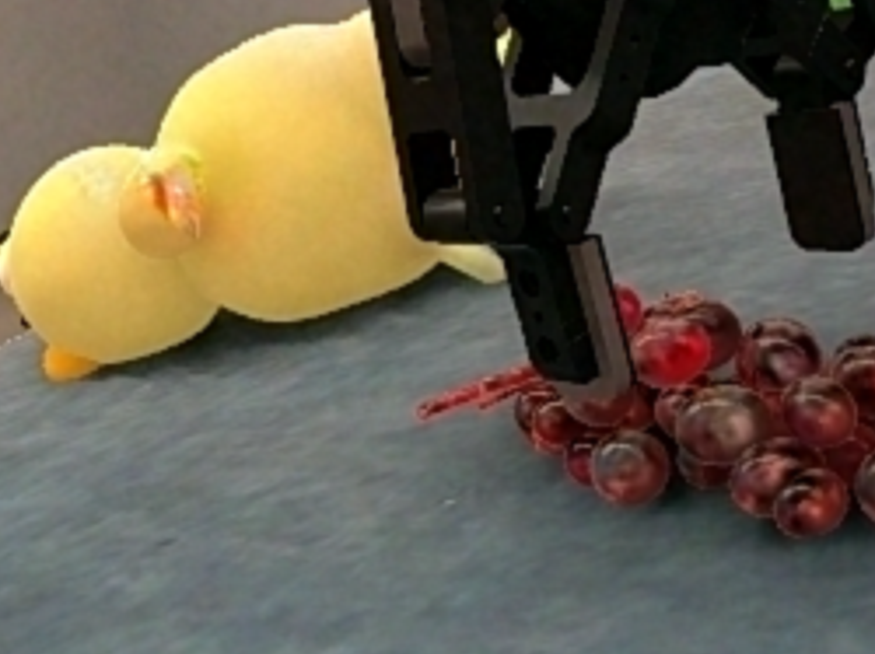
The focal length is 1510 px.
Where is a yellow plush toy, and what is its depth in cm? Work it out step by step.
Position in the image: (281, 194)
Endpoints: (196, 74), (251, 318)
Span in pixels = sqrt((251 - 196)^2 + (318 - 74)^2) = 250 px
Real span ≈ 9.5 cm
Distance from the camera = focal length * real span / span in pixels = 1510 * 9.5 / 250 = 57.4 cm
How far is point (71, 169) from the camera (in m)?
0.595
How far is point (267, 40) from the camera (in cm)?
56.1
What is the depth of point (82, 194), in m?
0.584
